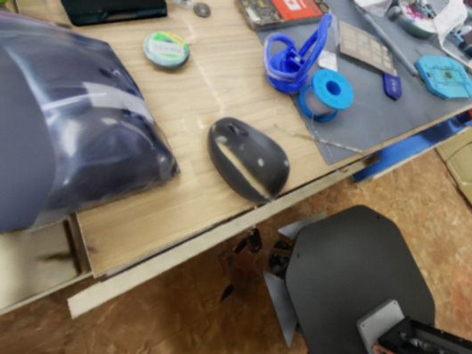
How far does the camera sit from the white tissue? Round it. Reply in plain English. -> The camera is 36 cm from the white tissue.
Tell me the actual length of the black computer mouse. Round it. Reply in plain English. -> I'd put the black computer mouse at 9 cm.
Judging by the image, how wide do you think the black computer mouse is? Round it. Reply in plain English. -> 6 cm, roughly.
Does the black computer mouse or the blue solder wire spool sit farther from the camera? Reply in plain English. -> The farther one is the blue solder wire spool.
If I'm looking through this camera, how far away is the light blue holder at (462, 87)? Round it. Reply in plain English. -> It's roughly 34 cm from the lens.
